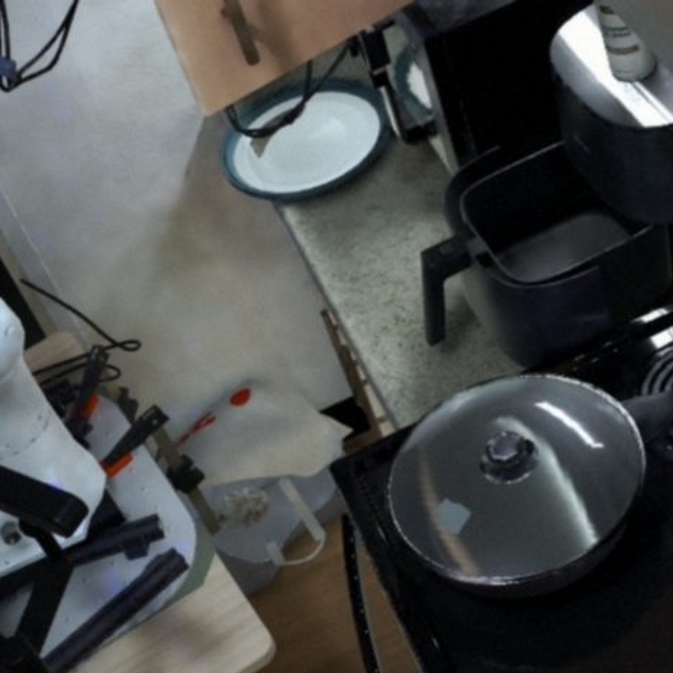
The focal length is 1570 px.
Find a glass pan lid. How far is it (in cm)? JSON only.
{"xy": [522, 505], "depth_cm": 155.7}
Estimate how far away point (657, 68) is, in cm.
172.4
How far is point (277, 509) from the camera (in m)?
2.98
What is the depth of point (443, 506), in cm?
158.8
